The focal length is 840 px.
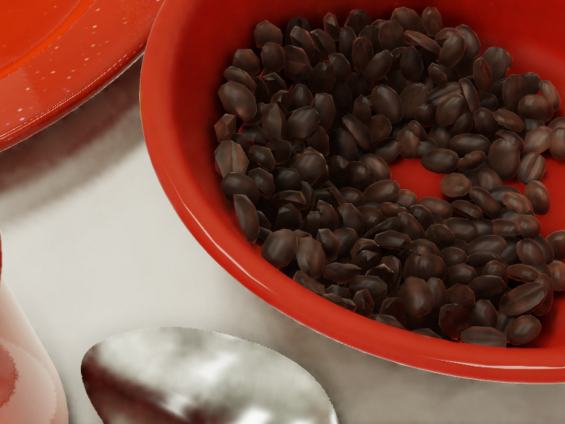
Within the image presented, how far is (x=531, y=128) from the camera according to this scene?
0.251 m

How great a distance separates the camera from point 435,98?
0.251 meters

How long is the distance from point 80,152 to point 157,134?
0.254 feet

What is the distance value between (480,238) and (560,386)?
0.043m

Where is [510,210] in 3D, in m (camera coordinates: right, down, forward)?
(0.063, 0.000, 0.233)

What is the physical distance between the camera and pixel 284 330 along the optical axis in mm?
222

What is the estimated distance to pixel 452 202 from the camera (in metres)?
0.236

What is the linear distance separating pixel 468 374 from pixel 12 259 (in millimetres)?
139

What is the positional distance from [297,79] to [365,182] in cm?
3.6

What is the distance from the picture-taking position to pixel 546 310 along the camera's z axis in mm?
216

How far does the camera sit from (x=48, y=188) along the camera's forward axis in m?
0.252

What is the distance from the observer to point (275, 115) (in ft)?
0.744

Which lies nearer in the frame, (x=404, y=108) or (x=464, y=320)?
(x=464, y=320)

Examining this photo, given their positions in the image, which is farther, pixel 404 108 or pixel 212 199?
pixel 404 108

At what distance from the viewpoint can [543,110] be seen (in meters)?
0.251

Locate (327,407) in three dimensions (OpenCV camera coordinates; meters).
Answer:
(0.011, 0.047, 0.204)

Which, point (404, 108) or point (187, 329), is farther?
point (404, 108)
